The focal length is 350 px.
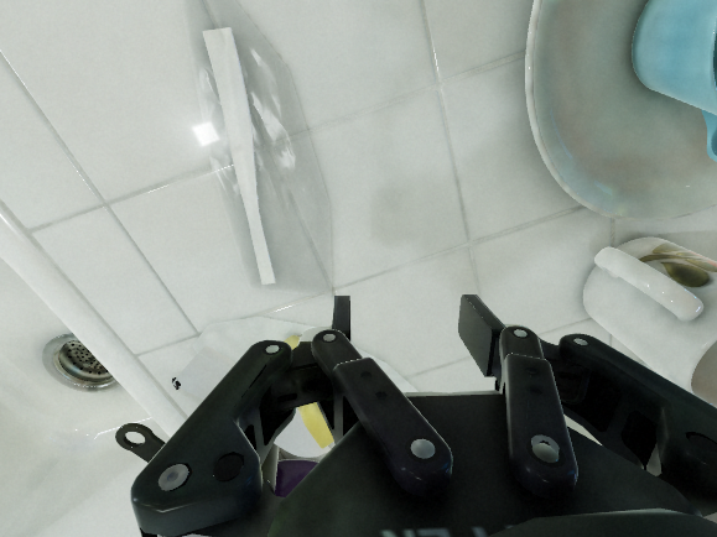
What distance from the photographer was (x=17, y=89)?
7.91 inches

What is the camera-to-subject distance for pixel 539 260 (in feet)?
0.896

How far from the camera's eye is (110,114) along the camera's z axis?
20.9 cm

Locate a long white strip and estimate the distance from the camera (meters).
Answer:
(218, 45), 0.191 meters

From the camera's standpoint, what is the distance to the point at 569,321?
0.993 feet

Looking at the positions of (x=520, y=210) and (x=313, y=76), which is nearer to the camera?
(x=313, y=76)

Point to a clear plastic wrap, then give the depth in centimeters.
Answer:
(287, 236), 24.6 centimeters

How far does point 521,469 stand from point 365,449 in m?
0.032

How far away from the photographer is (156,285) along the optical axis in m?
0.258

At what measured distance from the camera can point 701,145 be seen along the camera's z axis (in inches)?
9.16

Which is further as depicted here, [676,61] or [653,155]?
[653,155]

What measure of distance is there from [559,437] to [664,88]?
0.225 metres

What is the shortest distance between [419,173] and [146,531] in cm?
22.0

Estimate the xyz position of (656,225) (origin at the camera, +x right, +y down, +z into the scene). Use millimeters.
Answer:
(237, -34, 267)

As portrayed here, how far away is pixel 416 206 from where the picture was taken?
0.807ft

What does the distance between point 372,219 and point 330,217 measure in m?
0.030

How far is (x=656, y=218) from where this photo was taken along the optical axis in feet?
0.747

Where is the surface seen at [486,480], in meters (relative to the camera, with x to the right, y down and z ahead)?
(0.026, 0.043, 0.069)

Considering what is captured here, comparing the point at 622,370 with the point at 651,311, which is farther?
the point at 651,311
